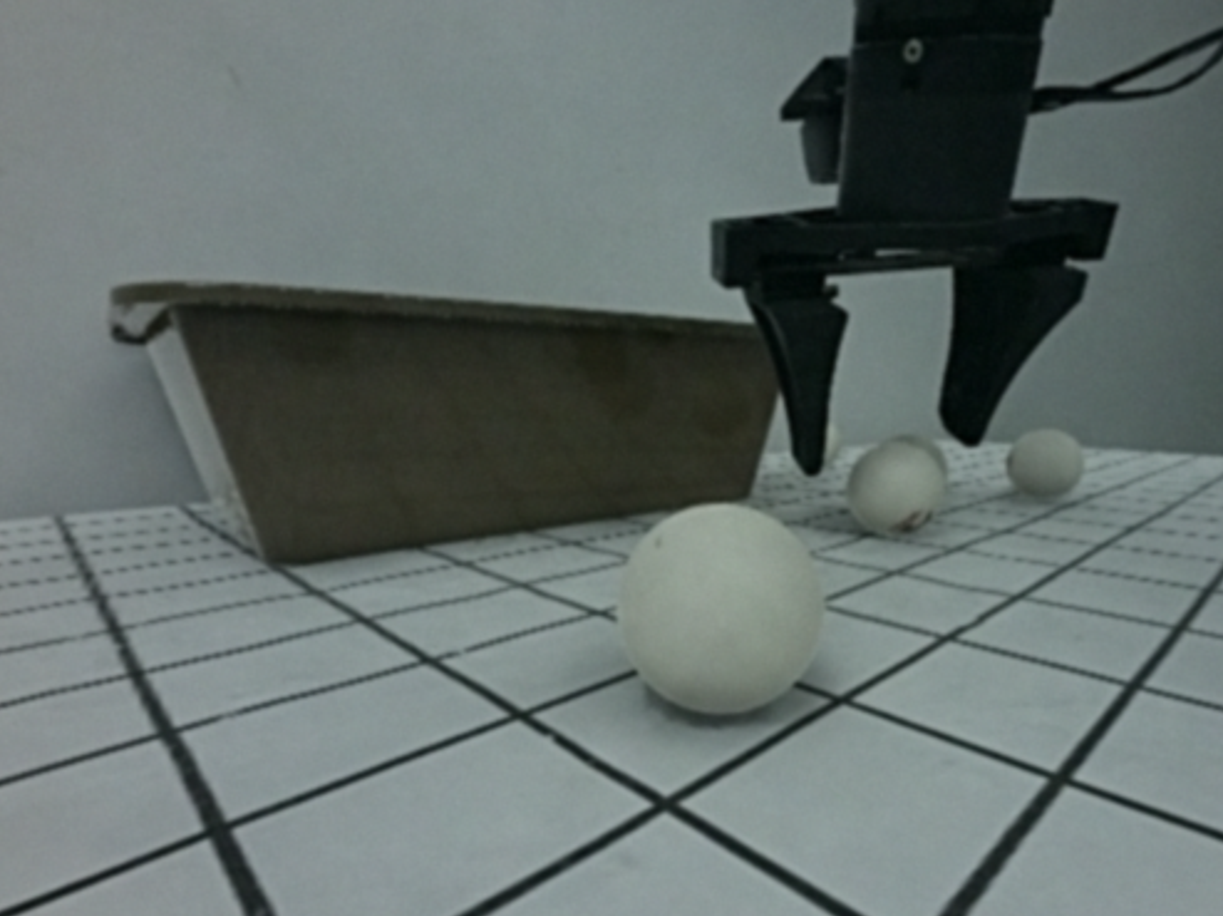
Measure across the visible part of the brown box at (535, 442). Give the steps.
True span ≈ 25.7 cm
Edge pixels: (176, 417), (761, 459)
Apparent span = √((761 − 176)² + (459 − 417)²) = 587 px
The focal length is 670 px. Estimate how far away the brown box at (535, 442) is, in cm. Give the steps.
Depth = focal length × true span ÷ apparent span = 670 × 25.7 ÷ 587 = 29.3 cm
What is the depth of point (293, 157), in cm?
38.5
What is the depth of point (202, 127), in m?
0.357
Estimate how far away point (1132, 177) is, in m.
1.172
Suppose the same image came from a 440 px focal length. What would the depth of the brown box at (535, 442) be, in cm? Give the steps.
Depth = focal length × true span ÷ apparent span = 440 × 25.7 ÷ 587 = 19.3 cm
